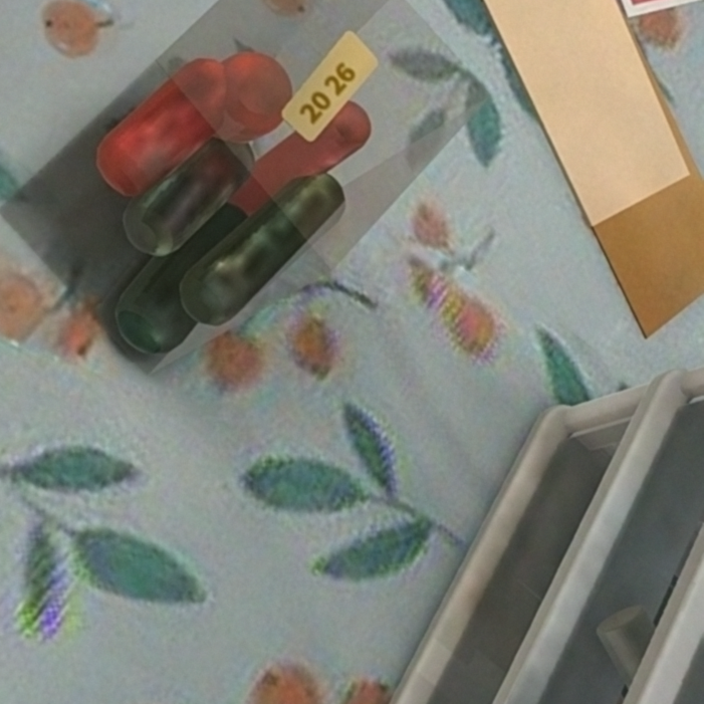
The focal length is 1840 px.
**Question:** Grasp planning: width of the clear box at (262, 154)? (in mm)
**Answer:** A gripper closing on the clear box at (262, 154) needs an opening of about 74 mm.

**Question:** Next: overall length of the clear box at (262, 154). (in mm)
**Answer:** Along its longest axis, the clear box at (262, 154) measures 141 mm.

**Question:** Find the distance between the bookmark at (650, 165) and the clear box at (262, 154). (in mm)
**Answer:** The vector from the bookmark at (650, 165) to the clear box at (262, 154) has a length of 276 mm.

